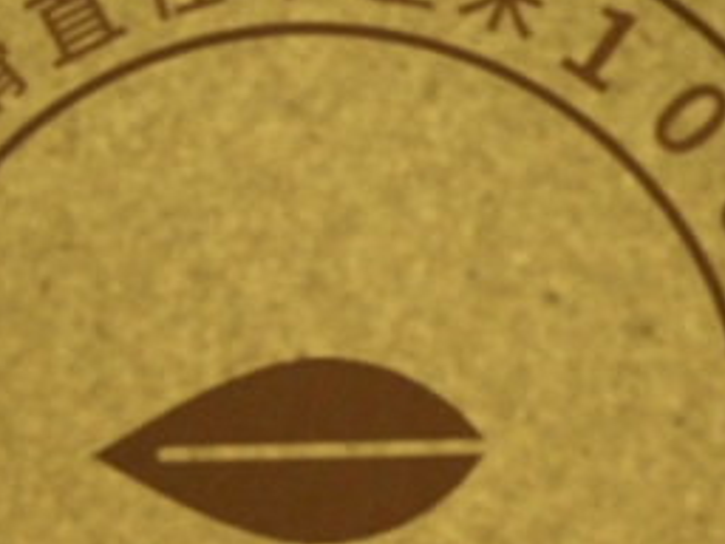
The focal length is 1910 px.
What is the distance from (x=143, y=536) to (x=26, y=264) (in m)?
0.021

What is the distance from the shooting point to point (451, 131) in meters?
0.135

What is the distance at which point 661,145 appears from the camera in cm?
13.5

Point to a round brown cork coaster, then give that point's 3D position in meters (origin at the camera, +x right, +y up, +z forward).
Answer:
(60,296), at (-0.021, -0.002, 0.132)

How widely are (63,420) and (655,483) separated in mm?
41

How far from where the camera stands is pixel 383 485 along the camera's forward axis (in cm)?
13.0

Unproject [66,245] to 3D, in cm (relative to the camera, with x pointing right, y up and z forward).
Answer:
(-2.1, 0.2, 13.3)

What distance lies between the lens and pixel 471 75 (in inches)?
5.36

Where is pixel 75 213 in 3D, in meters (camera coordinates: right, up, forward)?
(-0.020, 0.004, 0.134)

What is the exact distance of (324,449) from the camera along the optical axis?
0.130 metres

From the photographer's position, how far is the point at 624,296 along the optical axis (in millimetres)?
133

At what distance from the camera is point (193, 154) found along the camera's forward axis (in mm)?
135

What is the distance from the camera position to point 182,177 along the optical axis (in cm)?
13.4
